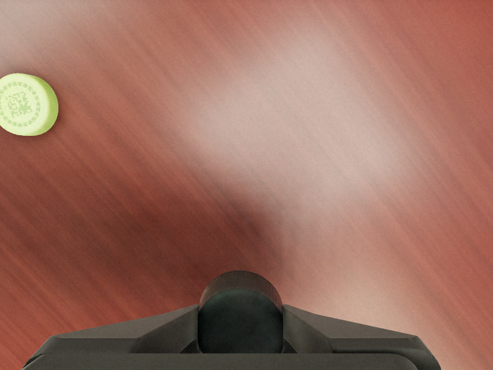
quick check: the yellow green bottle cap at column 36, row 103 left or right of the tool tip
Left.
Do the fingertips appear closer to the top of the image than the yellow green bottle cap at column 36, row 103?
No.
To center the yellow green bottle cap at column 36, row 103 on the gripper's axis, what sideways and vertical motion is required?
Left 10.3 centimeters and up 8.3 centimeters.
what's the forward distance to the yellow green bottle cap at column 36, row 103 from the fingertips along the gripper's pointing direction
6.2 centimeters.
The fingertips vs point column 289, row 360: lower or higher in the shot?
Higher.
